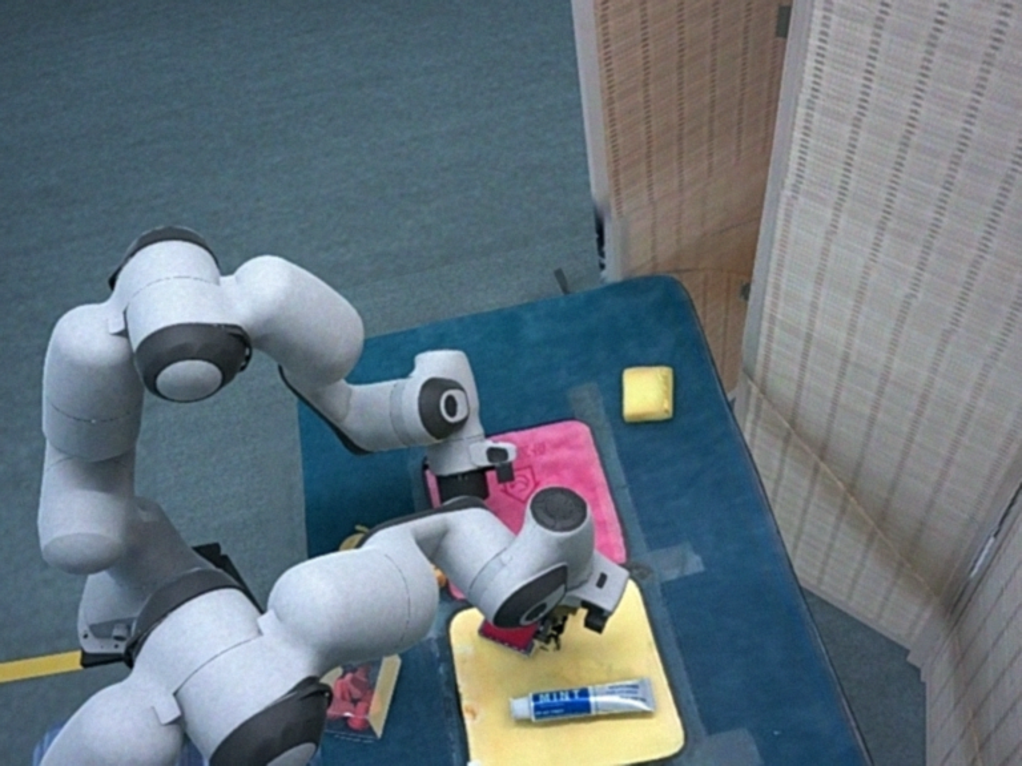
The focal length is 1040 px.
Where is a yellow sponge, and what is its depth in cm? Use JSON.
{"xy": [644, 392], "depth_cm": 173.1}
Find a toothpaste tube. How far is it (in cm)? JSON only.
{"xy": [560, 700], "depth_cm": 141.0}
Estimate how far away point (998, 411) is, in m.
1.537
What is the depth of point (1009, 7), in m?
1.125
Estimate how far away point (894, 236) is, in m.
1.439
